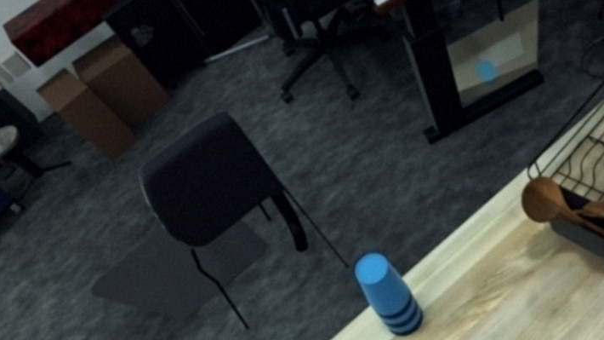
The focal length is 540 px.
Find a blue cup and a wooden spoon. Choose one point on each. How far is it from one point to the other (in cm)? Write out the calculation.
Blue cup: at (373, 277), depth ≈ 86.7 cm
Wooden spoon: at (552, 205), depth ≈ 87.5 cm
Offset across the image ≈ 31.1 cm
Depth offset = 87.5 − 86.7 = 0.8 cm
Total distance = √(offset across the image² + depth offset²) = √(31.1² + 0.8²) = 31.1 cm
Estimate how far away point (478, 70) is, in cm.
246.7
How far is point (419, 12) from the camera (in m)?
1.905
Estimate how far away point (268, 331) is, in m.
2.129
